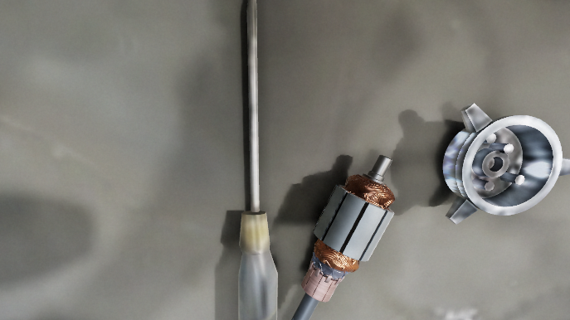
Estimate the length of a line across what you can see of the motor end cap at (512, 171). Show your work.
Real size: about 5.7 cm
Edges: (502, 215), (525, 115)
Size in pixels = sqrt((525 - 502)^2 + (215 - 115)^2) = 103 px
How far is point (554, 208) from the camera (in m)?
0.202
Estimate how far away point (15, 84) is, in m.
0.175
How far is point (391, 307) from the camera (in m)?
0.214
